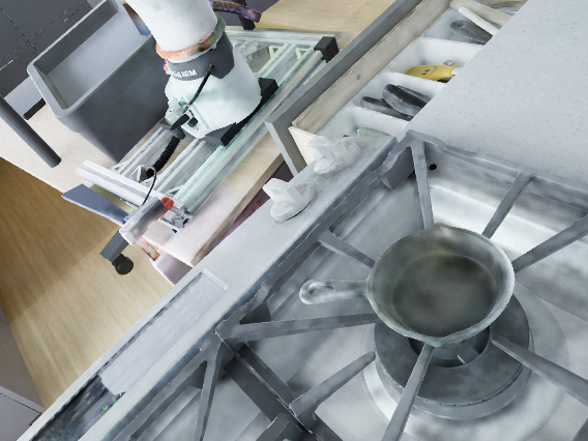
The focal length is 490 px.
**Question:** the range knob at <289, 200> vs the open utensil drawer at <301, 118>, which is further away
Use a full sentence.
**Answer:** Comparing the open utensil drawer at <301, 118> and the range knob at <289, 200>, the more distant object is the open utensil drawer.

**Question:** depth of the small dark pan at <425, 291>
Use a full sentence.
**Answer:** The z-distance from the camera to the small dark pan at <425, 291> is 37.0 cm.

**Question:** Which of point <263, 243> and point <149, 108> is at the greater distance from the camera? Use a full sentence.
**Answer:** Between point <263, 243> and point <149, 108>, the more distant from the lens is point <149, 108>.

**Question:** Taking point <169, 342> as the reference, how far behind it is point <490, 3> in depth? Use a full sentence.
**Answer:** The depth offset of point <490, 3> relative to point <169, 342> is 42.7 cm.

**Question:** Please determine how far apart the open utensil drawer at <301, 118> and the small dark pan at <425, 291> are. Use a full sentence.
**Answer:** The distance from the open utensil drawer at <301, 118> to the small dark pan at <425, 291> is 46.5 cm.

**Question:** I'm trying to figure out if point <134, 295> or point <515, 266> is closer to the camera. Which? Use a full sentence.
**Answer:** The nearer to the camera, of point <134, 295> and point <515, 266>, is point <515, 266>.

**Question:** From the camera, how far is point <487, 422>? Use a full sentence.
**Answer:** The estimated depth of point <487, 422> from the camera is 36.2 cm.

